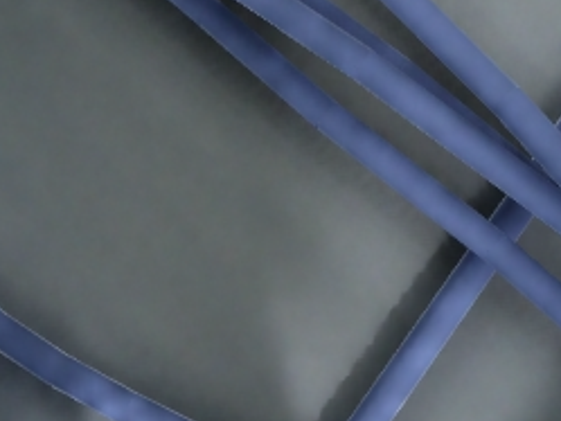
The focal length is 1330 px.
Please verify whether the lens is less than 100mm from point (435, 127).
no
What depth does the camera see point (451, 133) at? (Unit: mm)
196mm
Estimate the true distance between point (435, 127) and point (402, 95). (Unit: mm)
7mm
How far away does point (548, 196) sit from the point where this was shot? (Unit: mm)
193mm
What depth would a depth sensor at the camera report for point (402, 95)? (Unit: mm)
197mm
depth from camera for point (417, 372)
(Unit: mm)
202mm
Can you tell how far point (555, 145) is from the camera? (Unit: mm)
190mm
